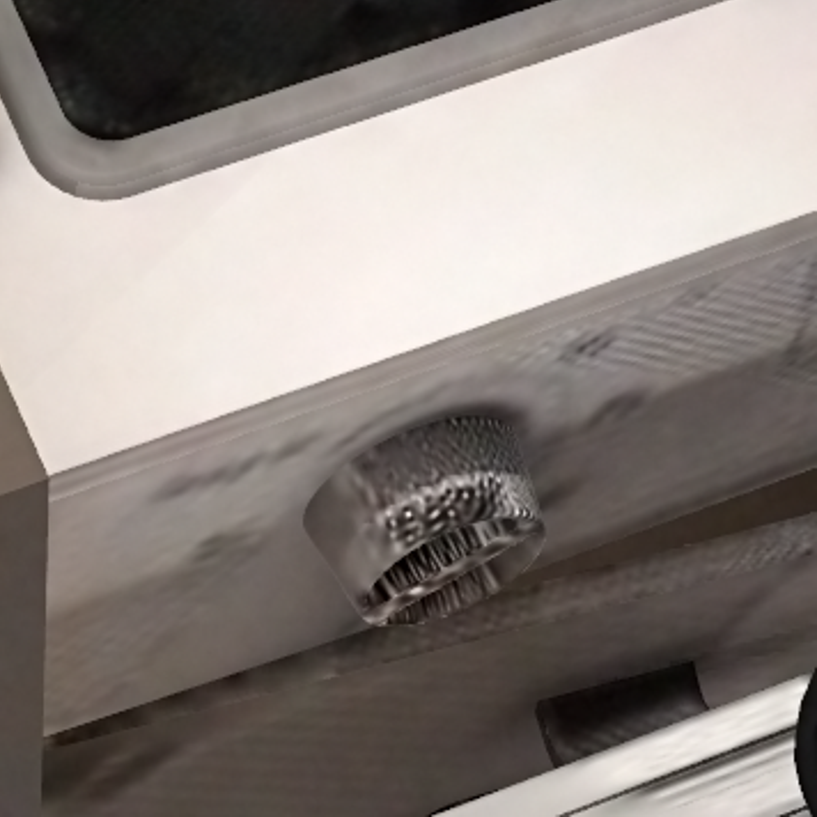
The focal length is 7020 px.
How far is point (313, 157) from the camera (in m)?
1.16
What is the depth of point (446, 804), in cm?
130.8
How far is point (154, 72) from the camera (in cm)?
116.6
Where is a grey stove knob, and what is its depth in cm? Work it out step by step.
Location: (450, 519)
Opposite edges: (332, 571), (527, 473)
Size in pixels = √((527 − 332)² + (571 − 473)²) = 218 px
True size ≈ 3.7 cm
Depth = focal length × true size / size in pixels = 7020 × 3.7 / 218 = 119.1 cm
